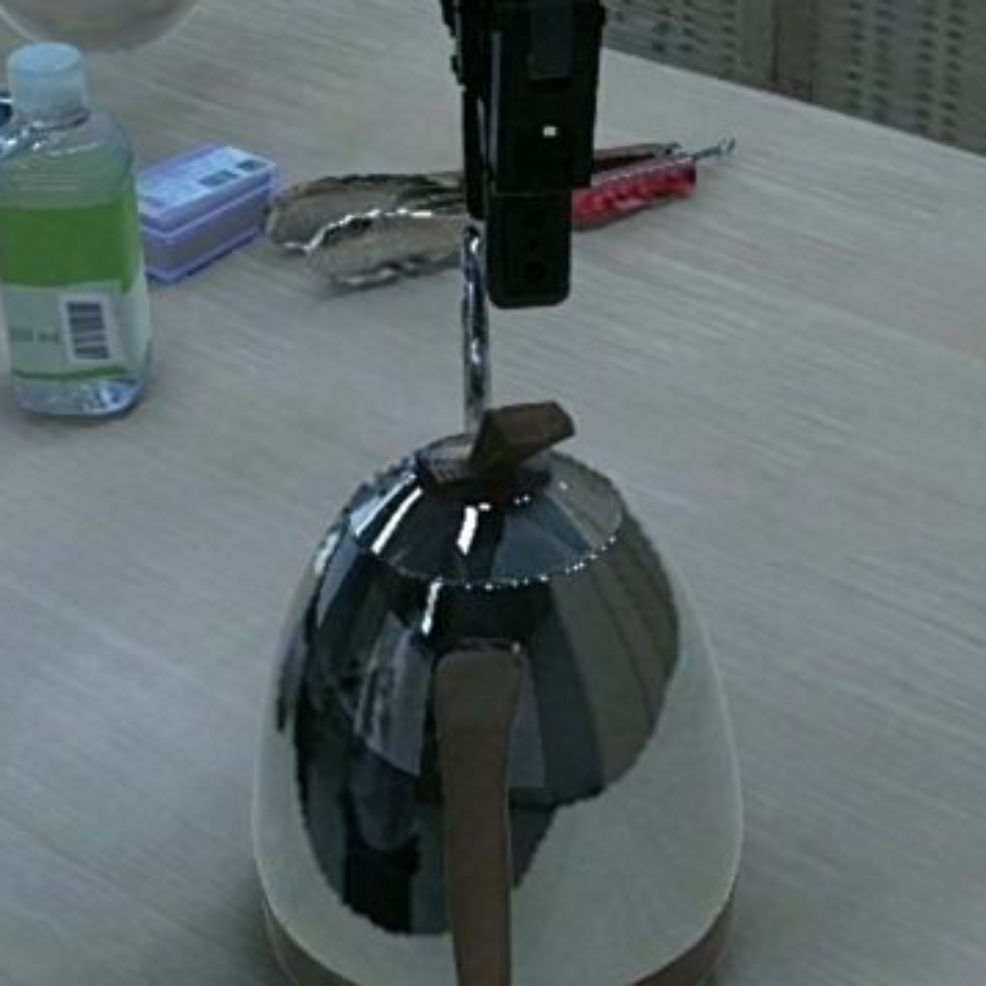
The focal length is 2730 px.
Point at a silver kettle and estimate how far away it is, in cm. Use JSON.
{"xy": [501, 810], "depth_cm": 72.1}
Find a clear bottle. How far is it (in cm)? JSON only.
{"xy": [89, 335], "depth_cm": 113.5}
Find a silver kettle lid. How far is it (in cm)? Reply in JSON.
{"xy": [517, 498], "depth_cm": 77.2}
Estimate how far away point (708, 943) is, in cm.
82.6
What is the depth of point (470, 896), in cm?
72.6
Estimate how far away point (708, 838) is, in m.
0.807
